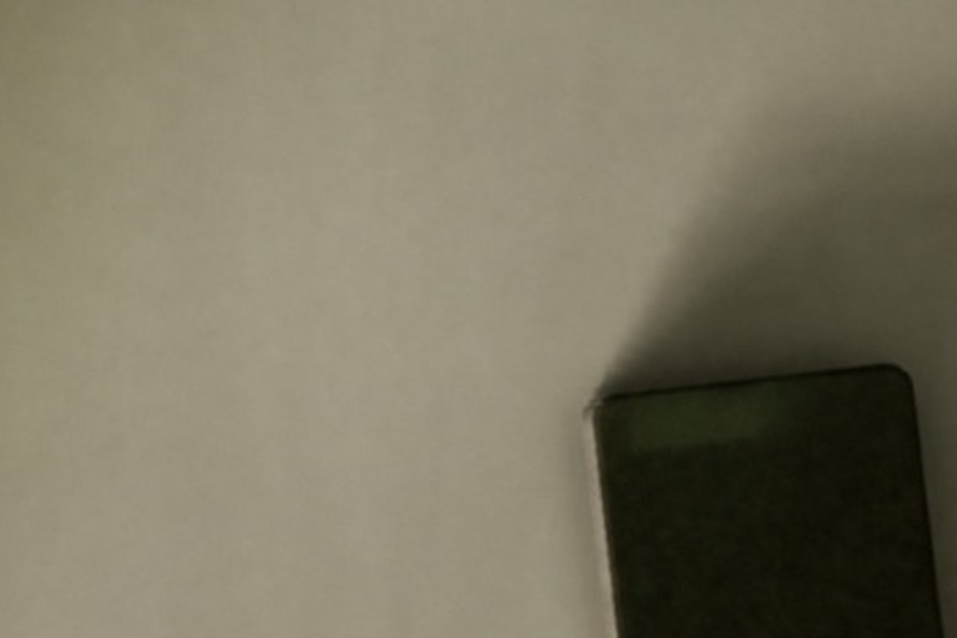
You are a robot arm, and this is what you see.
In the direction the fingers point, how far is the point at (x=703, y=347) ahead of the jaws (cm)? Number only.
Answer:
12.3
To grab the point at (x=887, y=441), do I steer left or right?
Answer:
right
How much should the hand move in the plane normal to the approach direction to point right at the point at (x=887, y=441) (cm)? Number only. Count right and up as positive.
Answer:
(6.2, -2.8)
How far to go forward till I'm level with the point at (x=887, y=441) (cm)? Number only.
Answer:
8.7
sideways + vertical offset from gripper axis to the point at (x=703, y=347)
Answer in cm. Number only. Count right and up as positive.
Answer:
(3.9, -2.4)
